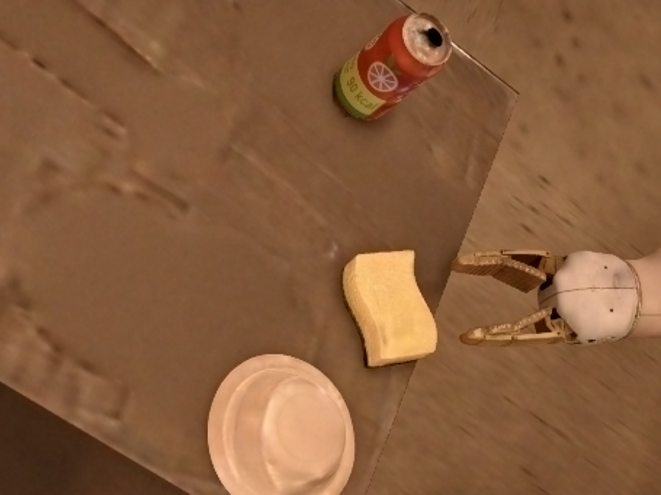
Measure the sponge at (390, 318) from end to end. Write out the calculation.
Real size ≈ 11.0 cm
Endpoints: (371, 254), (403, 362)
Size in pixels = √((403 − 371)² + (362 − 254)²) = 113 px
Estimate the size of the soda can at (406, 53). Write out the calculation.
Real size ≈ 12.6 cm
Endpoints: (341, 103), (444, 26)
Size in pixels = √((444 − 341)² + (103 − 26)²) = 129 px
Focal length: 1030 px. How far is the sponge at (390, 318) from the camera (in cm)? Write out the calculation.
Distance from the camera = focal length × real size / size in pixels = 1030 × 11.0 / 113 = 100.3 cm
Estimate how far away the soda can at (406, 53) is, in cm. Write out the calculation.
Distance from the camera = focal length × real size / size in pixels = 1030 × 12.6 / 129 = 100.6 cm
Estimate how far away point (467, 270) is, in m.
1.023
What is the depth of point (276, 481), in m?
0.891
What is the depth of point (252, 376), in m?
0.932
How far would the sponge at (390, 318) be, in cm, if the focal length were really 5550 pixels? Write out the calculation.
Distance from the camera = focal length × real size / size in pixels = 5550 × 11.0 / 113 = 540.3 cm
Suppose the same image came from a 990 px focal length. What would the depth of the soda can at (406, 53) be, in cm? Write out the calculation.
Distance from the camera = focal length × real size / size in pixels = 990 × 12.6 / 129 = 96.7 cm
